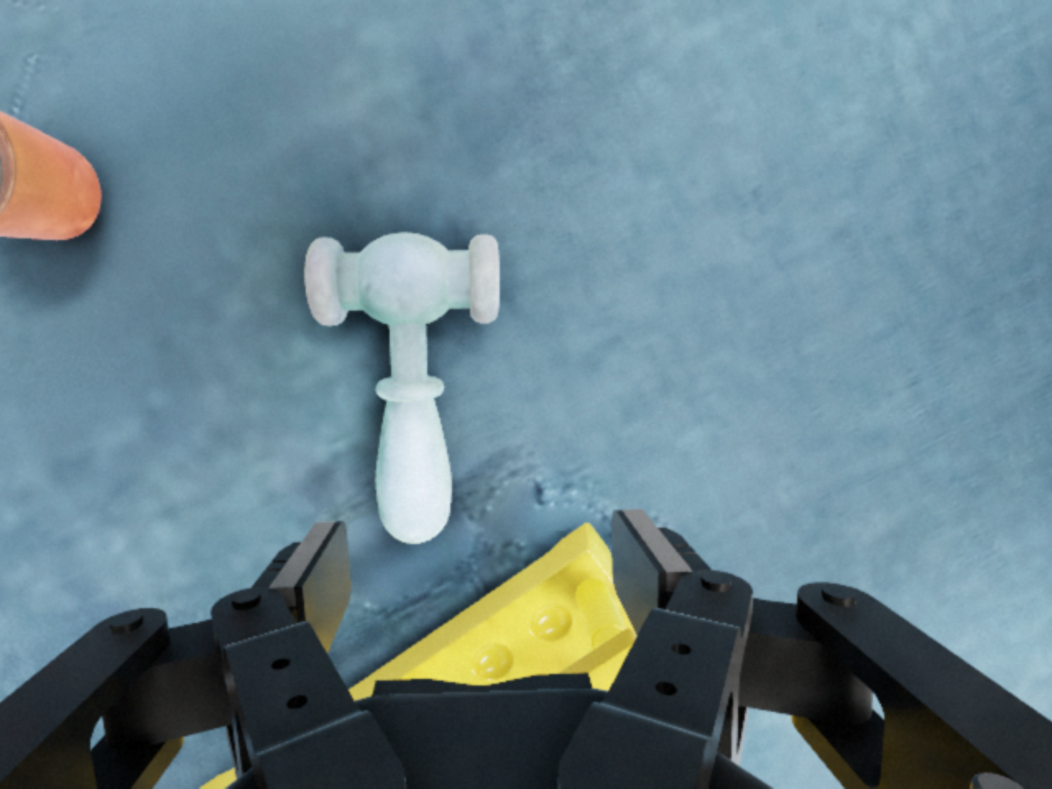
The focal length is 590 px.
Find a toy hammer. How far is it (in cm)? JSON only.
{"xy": [419, 288], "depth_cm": 21.6}
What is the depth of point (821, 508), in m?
0.263
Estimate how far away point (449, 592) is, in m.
0.271
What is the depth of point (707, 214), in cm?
24.3
